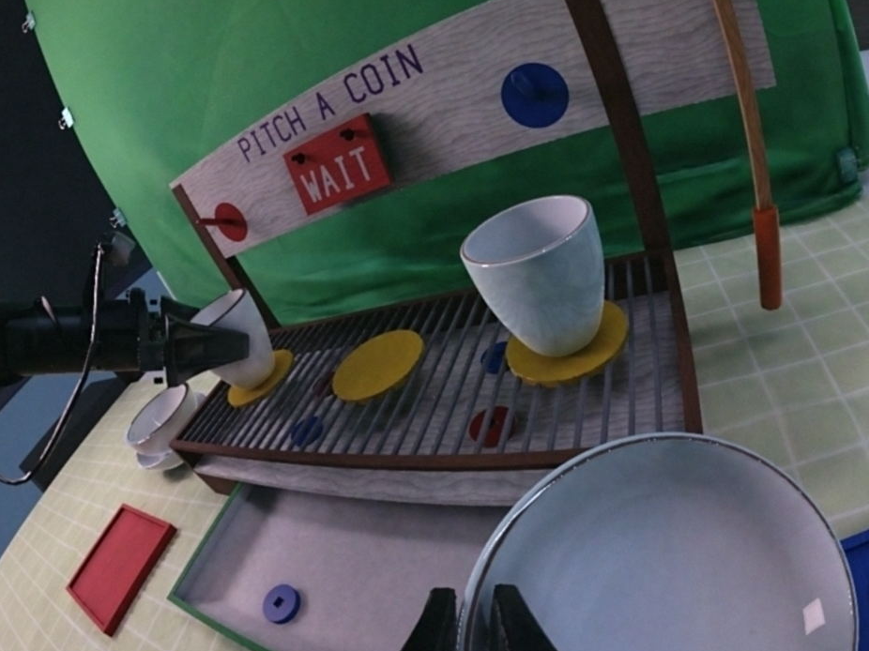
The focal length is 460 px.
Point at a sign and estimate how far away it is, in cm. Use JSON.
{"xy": [334, 167], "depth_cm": 32.5}
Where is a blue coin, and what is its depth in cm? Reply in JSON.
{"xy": [281, 616], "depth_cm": 22.9}
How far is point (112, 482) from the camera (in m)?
0.478
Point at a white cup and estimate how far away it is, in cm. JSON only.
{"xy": [531, 256], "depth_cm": 20.5}
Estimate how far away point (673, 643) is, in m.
0.110
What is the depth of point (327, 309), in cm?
60.4
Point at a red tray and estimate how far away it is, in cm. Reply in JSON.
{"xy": [121, 577], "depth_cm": 30.4}
